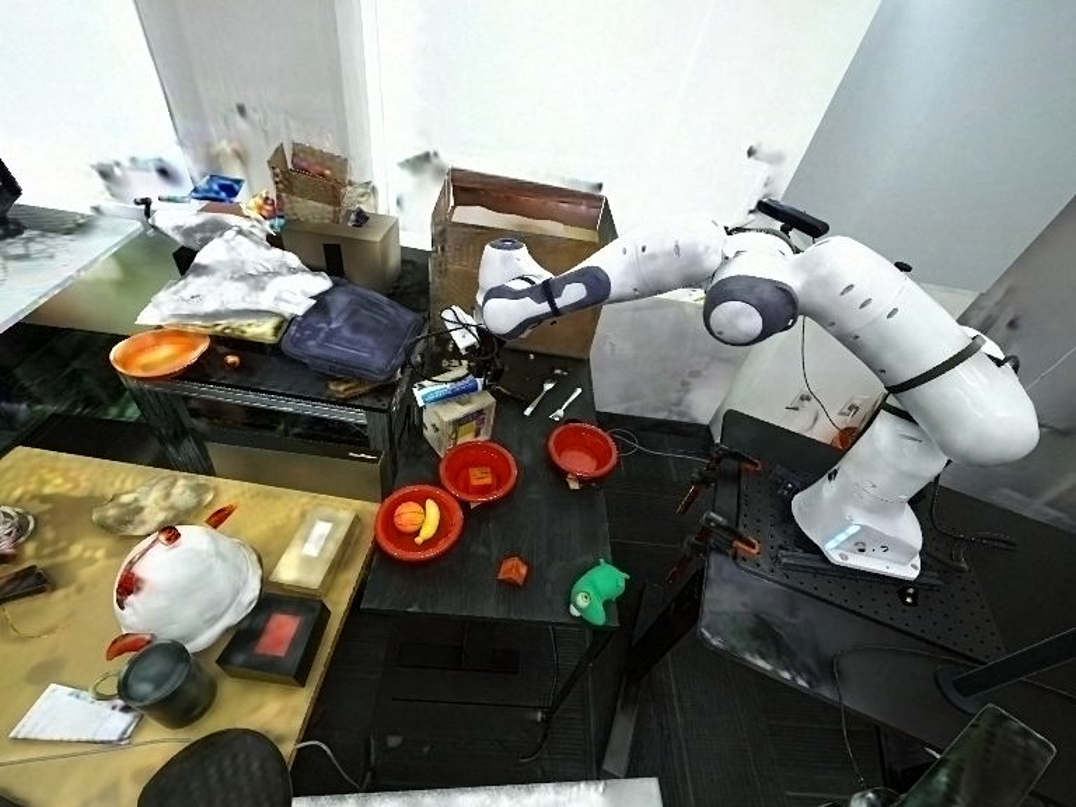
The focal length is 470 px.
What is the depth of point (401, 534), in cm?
98.4
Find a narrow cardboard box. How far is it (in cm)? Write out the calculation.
Location: (313, 573)
Opposite edges: (293, 538), (343, 563)
Size in the image = sqrt((343 - 293)**2 + (563 - 538)**2) = 56 px
True size ~ 10.2 cm
Distance = focal length * true size / size in the image = 470 * 10.2 / 56 = 85.6 cm
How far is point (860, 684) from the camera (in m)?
0.73
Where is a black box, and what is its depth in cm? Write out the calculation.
Location: (292, 633)
Opposite edges: (241, 626), (316, 653)
Size in the image = sqrt((316 - 241)**2 + (653 - 626)**2) = 80 px
True size ~ 12.4 cm
Distance = focal length * true size / size in the image = 470 * 12.4 / 80 = 72.8 cm
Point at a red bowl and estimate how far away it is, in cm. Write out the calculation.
Location: (587, 450)
Opposite edges: (548, 450), (616, 450)
Size in the image = 616 - 548 = 68 px
True size ~ 17.5 cm
Distance = focal length * true size / size in the image = 470 * 17.5 / 68 = 121.0 cm
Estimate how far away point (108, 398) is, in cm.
201.8
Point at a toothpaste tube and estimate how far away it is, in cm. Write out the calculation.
Location: (439, 390)
Opposite edges: (416, 397), (481, 386)
Size in the image = sqrt((481 - 416)**2 + (397 - 386)**2) = 66 px
True size ~ 15.2 cm
Distance = focal length * true size / size in the image = 470 * 15.2 / 66 = 108.2 cm
